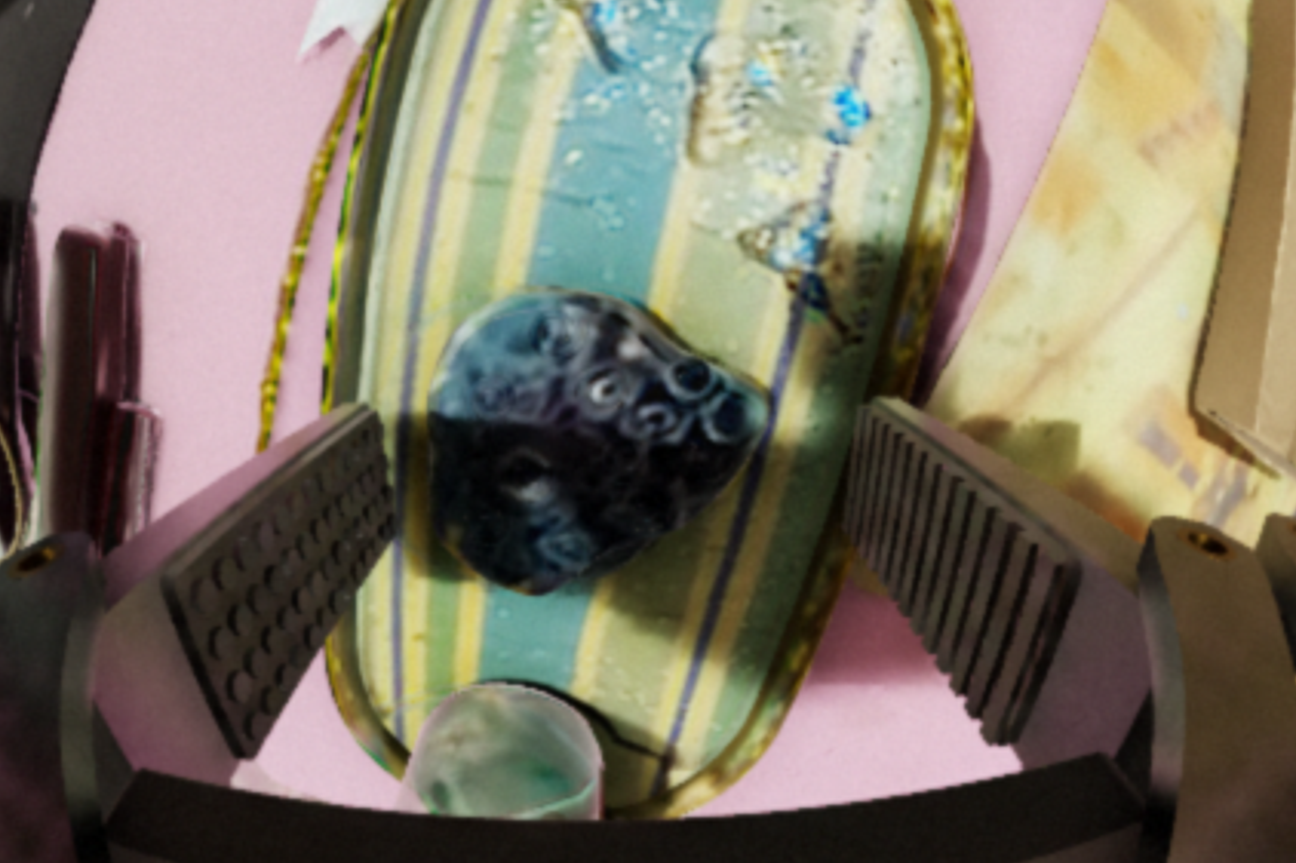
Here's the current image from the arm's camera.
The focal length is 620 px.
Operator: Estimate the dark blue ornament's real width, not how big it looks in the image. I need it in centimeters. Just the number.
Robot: 5
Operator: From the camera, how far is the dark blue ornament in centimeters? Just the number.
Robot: 10
